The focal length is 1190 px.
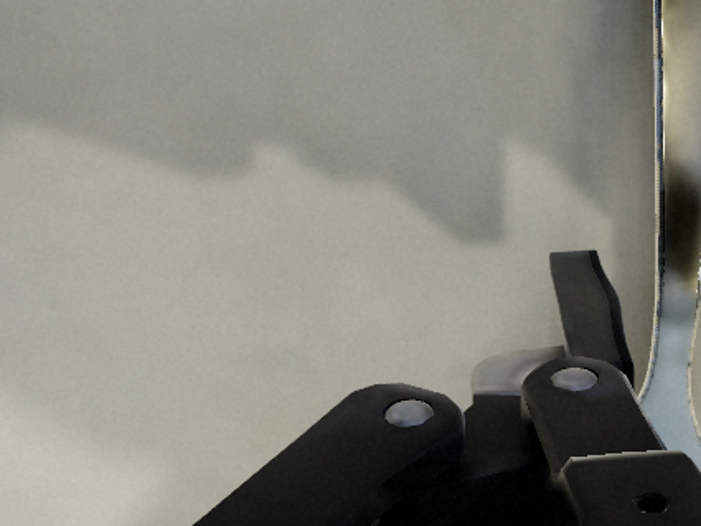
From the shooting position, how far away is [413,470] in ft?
0.383

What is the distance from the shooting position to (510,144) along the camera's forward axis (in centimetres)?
19.3

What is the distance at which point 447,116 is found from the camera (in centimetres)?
19.2

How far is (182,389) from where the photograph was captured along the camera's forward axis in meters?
0.214

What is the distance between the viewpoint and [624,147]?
0.631ft

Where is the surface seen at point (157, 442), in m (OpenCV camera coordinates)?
(-0.035, 0.033, 0.218)

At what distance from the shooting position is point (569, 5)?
0.604 ft

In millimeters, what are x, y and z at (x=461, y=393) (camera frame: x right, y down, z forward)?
(20, 23, 211)

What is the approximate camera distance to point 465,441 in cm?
12.8

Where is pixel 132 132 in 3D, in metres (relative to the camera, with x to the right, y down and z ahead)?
(-0.036, -0.021, 0.196)

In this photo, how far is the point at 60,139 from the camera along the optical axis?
0.646 feet

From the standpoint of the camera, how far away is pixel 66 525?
22.6 centimetres
